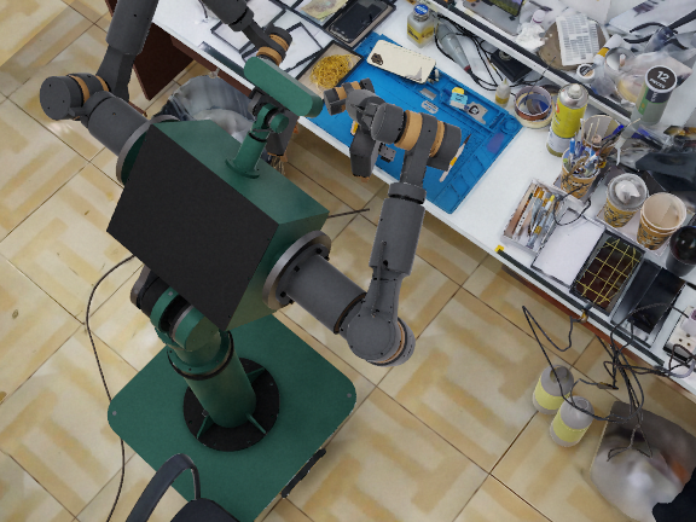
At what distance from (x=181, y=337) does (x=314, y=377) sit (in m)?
0.73

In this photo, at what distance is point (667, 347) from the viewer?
1952mm

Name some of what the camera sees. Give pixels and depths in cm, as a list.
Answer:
- sticker sheet (572, 52): 215.9 cm
- black tumbler (692, 238): 193.4 cm
- blue silicone repair mat (458, 178): 215.8 cm

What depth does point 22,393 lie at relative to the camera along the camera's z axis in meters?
2.77

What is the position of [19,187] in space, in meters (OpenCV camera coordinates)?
(-1.057, -0.236, 3.074)

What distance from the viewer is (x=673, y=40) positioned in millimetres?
2070

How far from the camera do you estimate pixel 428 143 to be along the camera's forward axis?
5.187 feet

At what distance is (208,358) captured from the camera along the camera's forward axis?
2.02 m

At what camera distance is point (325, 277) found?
164.5 centimetres

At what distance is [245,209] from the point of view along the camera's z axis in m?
1.63

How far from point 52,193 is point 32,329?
0.47 m

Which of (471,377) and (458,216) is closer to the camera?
(458,216)

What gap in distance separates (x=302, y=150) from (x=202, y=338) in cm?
134.1

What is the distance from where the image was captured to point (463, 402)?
2.69 metres

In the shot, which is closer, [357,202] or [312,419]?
[312,419]

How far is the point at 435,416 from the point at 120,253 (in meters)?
1.10

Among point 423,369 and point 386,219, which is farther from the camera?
point 423,369

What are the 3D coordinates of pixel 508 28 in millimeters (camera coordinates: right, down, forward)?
(376, -547, 2206)
